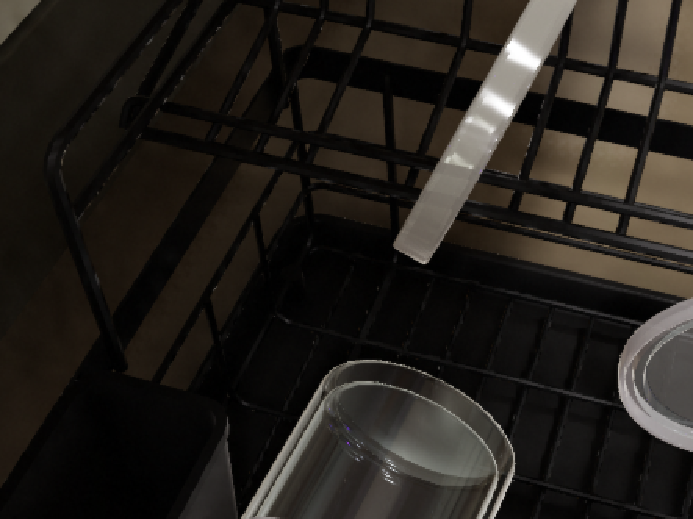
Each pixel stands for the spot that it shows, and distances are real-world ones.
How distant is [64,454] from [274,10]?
13.8 centimetres

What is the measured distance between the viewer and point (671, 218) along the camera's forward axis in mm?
299

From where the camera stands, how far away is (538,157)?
548mm

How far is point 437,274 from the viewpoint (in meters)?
0.480

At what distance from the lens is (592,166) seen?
1.776 feet

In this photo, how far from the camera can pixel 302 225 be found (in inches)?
19.99

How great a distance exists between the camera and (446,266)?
495mm

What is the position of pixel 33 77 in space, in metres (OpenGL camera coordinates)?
(-0.119, 0.070, -0.475)

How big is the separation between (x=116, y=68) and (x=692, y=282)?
0.279 m

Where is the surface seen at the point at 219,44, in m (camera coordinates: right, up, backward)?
(-0.064, 0.109, -0.615)

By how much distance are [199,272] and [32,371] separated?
0.076m

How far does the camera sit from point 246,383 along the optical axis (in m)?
0.472

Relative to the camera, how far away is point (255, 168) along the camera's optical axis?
55.5cm

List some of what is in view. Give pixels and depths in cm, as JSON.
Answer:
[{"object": "narrow whitish strip", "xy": [434, 218], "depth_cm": 28.0}, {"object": "black dish rack", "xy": [540, 325], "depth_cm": 47.9}]
